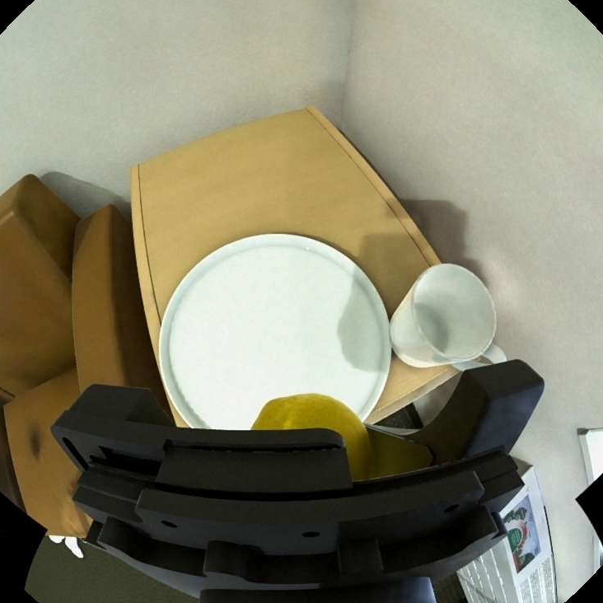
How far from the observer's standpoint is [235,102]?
0.445 m

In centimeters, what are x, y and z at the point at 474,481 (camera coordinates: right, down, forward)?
(2.4, 2.5, 2.7)

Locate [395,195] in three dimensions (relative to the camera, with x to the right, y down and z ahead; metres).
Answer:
(0.201, -0.225, 0.537)

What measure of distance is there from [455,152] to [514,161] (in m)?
0.108

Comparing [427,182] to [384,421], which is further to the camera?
[384,421]

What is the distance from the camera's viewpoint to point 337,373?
0.961 feet

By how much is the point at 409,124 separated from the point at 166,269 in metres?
0.461

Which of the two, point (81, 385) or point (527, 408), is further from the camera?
point (81, 385)

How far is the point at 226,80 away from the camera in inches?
15.41

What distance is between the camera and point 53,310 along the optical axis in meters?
0.413

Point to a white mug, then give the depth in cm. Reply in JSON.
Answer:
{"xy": [427, 327], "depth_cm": 31.0}

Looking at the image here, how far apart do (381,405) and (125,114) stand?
2.046 ft

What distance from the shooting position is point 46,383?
0.547 metres

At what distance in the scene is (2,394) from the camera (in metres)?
0.483

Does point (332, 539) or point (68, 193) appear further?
point (68, 193)

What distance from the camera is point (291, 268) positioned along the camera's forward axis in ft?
1.105

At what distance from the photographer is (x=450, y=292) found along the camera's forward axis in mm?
269

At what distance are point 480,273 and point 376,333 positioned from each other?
24.3 cm
